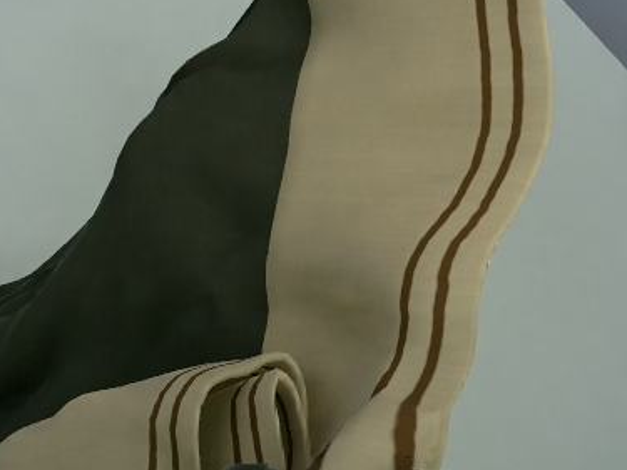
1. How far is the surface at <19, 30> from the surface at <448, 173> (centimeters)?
20.3 centimeters.
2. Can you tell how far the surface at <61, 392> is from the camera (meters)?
0.204 meters.
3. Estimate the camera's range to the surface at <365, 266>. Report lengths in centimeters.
14.5 centimeters.
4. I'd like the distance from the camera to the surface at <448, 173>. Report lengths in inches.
6.0 inches.
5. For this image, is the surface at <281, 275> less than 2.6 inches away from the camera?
No.
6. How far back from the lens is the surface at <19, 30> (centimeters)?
32.2 centimeters.
